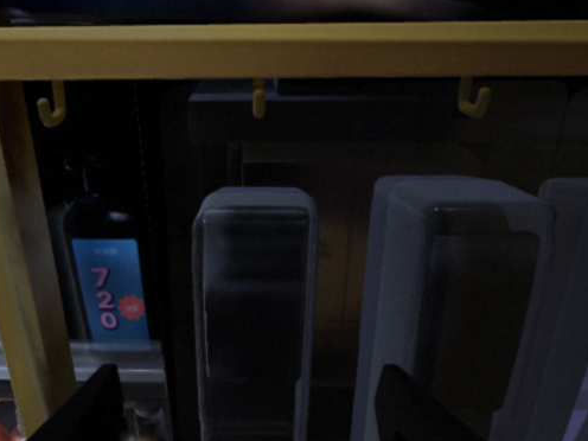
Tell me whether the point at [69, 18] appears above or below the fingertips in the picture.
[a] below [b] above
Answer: [b] above
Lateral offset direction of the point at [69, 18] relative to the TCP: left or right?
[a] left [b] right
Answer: [a] left
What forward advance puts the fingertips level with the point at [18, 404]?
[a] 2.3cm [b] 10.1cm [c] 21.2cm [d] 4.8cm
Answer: [b] 10.1cm
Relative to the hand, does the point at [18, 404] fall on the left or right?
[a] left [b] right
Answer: [a] left
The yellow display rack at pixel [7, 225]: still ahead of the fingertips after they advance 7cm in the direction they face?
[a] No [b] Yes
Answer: [b] Yes
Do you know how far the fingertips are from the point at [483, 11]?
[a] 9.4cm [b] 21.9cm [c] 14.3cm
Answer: [b] 21.9cm
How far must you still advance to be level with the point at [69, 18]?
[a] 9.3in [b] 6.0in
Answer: [b] 6.0in
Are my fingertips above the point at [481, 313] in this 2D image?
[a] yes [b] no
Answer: [b] no
